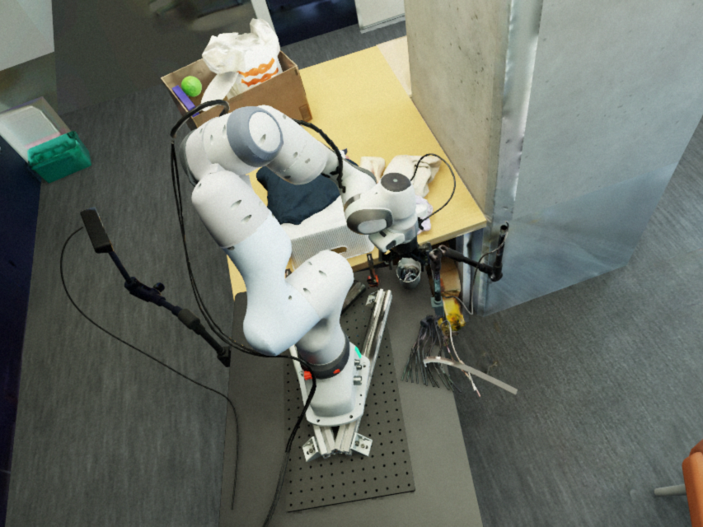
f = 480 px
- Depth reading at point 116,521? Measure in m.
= 2.01
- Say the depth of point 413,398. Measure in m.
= 1.23
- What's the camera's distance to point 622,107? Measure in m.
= 1.42
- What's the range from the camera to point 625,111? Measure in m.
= 1.43
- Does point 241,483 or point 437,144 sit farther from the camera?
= point 437,144
